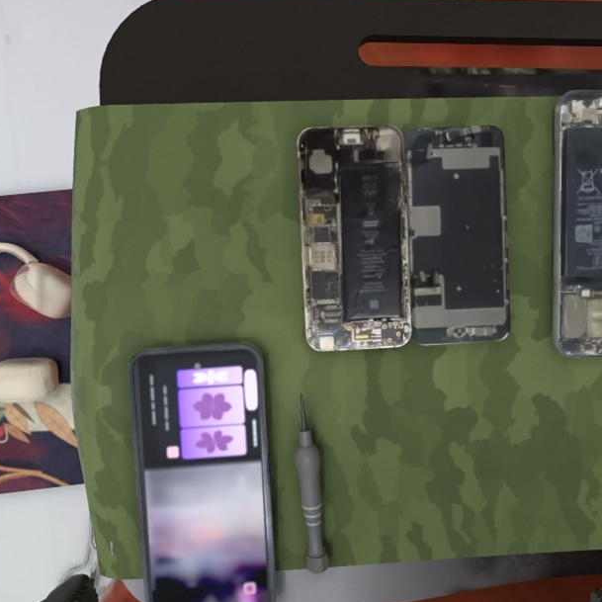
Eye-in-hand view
direct distance the grey precision screwdriver at (312, 506)–the open dark phone at (598, 176) (m) ... 0.27
the grey precision screwdriver at (312, 506) depth (m) ... 0.31
lens-to-open dark phone at (598, 176) distance (m) ... 0.31
nearest pick (the spot at pixel (279, 321), the cream headphones at (42, 288)) ... spot at pixel (279, 321)
